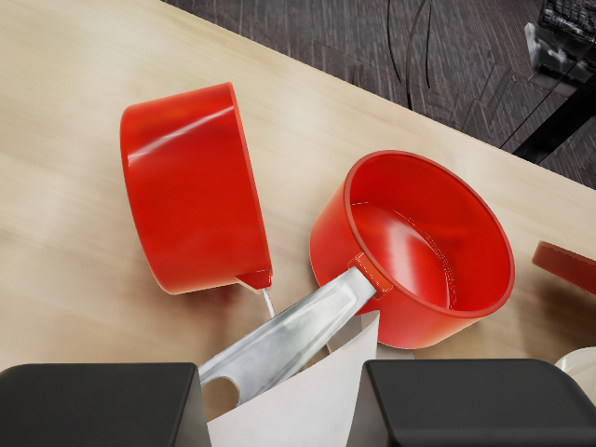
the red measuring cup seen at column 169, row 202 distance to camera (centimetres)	13
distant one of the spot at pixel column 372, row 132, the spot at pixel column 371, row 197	spot at pixel column 372, row 132
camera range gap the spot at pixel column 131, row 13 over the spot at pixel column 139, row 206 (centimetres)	12
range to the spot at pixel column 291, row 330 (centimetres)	14
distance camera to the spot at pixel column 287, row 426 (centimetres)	11
